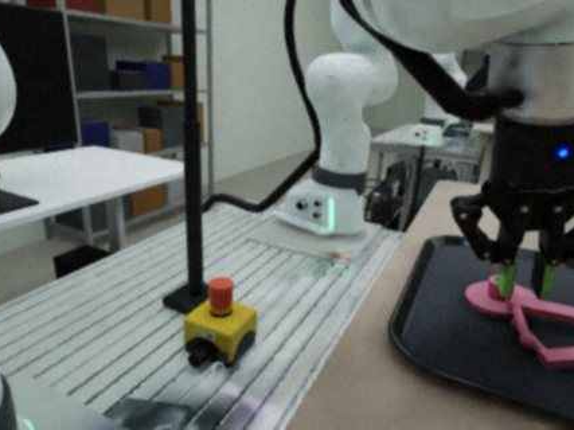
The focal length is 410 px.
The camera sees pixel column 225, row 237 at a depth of 0.956 metres.
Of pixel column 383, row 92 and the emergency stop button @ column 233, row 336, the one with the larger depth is pixel column 383, row 92.
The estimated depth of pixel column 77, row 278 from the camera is 0.744 metres.
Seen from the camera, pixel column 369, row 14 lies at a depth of 0.283 metres.
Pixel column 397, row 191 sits 2.130 metres from the camera.
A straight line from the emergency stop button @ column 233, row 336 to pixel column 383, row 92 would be 0.632 metres long.
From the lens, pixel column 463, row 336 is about 0.413 metres away.
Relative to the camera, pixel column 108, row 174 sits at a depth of 1.381 metres.
